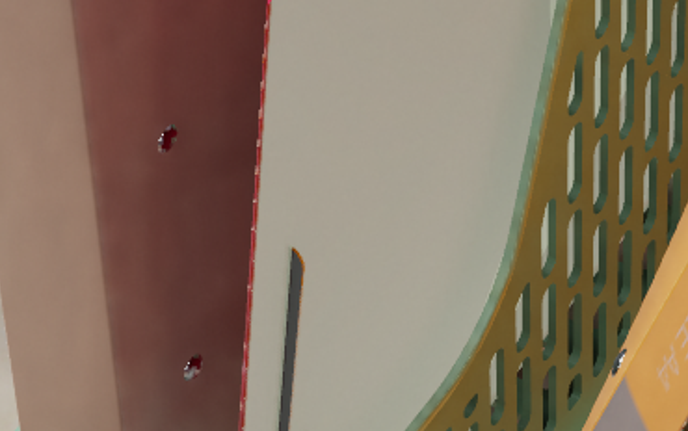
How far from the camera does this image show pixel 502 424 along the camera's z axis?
1.283 meters

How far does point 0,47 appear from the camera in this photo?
1096 mm

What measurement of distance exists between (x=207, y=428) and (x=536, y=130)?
0.352ft

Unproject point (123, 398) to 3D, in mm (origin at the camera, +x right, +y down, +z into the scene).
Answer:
(-51, 42, 1193)

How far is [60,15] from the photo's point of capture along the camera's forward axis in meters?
1.090

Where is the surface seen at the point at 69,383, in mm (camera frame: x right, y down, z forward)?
(-63, 39, 1186)

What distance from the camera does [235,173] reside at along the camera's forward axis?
119.4cm

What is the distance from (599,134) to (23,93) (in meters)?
0.199

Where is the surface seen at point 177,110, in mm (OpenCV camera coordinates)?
(-37, -23, 1154)

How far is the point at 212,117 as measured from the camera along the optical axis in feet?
3.845

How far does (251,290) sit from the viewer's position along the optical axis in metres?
1.100

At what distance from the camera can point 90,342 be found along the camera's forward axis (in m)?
1.175

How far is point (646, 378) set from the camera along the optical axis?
1.058 metres

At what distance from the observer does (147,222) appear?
1.165 m
